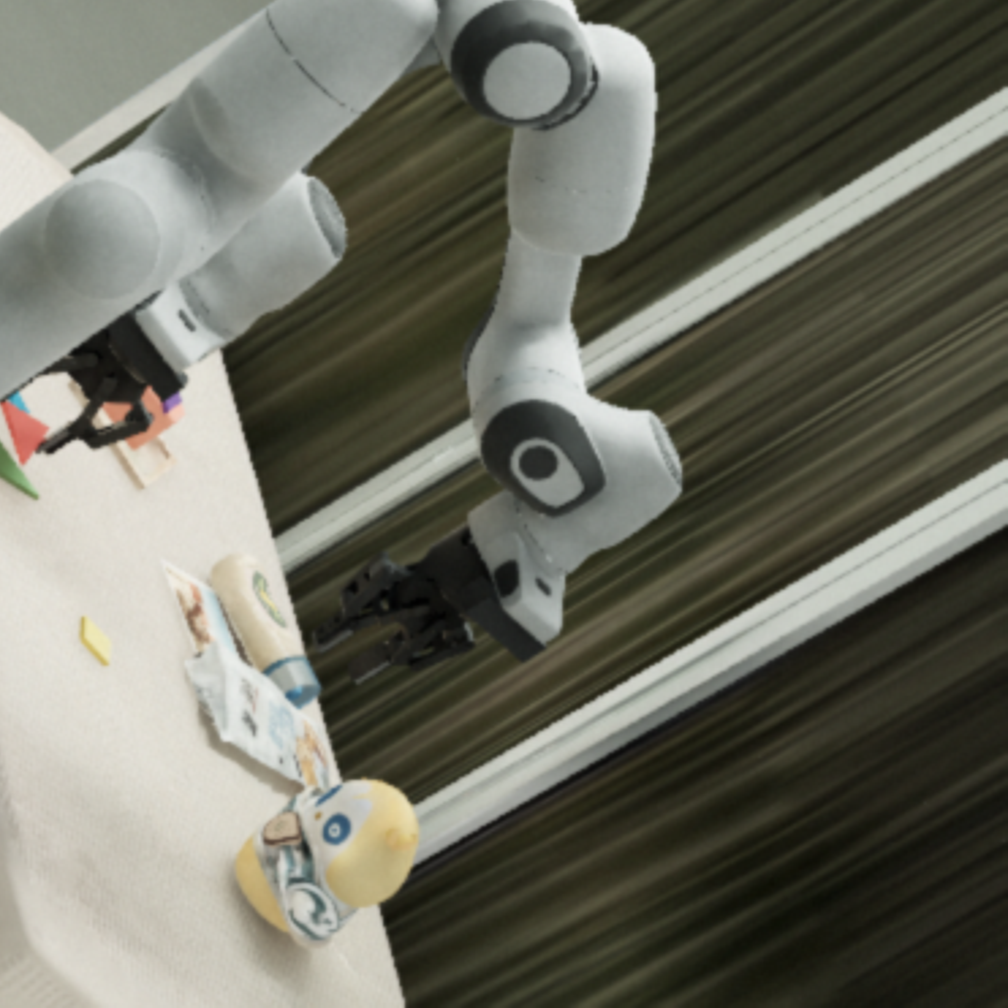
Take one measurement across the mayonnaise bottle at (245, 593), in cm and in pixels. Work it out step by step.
True span ≈ 11.4 cm
Edge pixels: (227, 557), (279, 659)
Apparent span = √((279 − 227)² + (659 − 557)²) = 114 px
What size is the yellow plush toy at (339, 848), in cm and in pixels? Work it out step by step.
True span ≈ 16.0 cm
Edge pixels: (261, 915), (401, 796)
Apparent span = √((401 − 261)² + (915 − 796)²) = 184 px
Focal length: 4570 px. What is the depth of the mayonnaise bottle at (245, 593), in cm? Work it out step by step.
Depth = focal length × true span / apparent span = 4570 × 11.4 / 114 = 457.0 cm
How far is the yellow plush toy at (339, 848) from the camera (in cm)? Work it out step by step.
Depth = focal length × true span / apparent span = 4570 × 16.0 / 184 = 397.4 cm
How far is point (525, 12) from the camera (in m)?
3.459
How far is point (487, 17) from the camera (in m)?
3.465
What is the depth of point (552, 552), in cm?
378.9
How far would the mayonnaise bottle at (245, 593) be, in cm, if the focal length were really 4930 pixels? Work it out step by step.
Depth = focal length × true span / apparent span = 4930 × 11.4 / 114 = 493.0 cm
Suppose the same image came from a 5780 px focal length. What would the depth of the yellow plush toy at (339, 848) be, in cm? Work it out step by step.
Depth = focal length × true span / apparent span = 5780 × 16.0 / 184 = 502.6 cm
